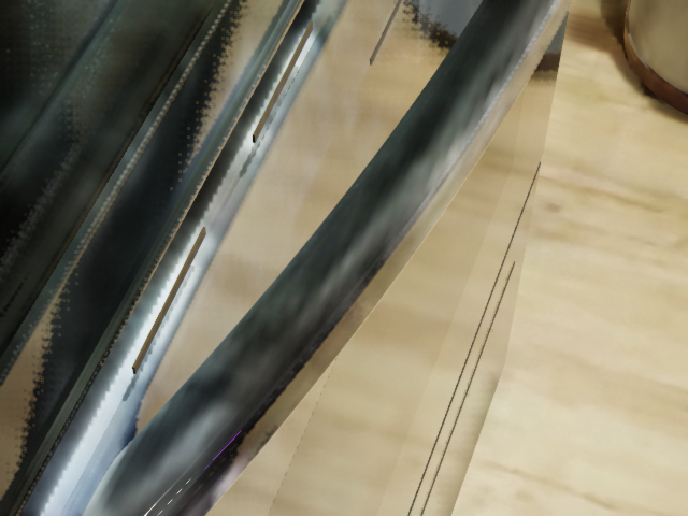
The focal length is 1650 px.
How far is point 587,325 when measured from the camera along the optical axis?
1.500 meters

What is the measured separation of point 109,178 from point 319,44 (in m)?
0.146

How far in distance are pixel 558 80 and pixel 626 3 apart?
0.149 meters

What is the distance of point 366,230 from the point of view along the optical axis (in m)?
0.443

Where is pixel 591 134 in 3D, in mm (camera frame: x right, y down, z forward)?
(249, -124, 1660)

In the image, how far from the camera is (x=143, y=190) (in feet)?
1.208

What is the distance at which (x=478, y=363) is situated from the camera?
1203 millimetres

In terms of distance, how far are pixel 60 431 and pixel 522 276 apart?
120.6cm

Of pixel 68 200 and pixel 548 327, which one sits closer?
pixel 68 200

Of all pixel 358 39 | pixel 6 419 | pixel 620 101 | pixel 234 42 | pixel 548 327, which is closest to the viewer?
pixel 6 419

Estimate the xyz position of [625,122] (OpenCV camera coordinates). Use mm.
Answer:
(284, -138, 1673)

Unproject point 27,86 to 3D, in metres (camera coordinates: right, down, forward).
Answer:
(-0.072, -0.039, 0.378)

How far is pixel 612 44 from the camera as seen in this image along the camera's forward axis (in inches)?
68.87

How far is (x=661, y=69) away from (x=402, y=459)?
2.800 ft

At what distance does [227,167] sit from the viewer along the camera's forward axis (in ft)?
1.454

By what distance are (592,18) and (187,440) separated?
4.734 feet

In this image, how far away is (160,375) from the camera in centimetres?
41.4

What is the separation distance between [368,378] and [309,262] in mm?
303

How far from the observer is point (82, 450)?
0.384m

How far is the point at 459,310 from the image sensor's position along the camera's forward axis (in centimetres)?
99.7

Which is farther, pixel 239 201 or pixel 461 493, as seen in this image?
pixel 461 493

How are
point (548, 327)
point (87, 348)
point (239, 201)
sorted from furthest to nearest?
1. point (548, 327)
2. point (239, 201)
3. point (87, 348)
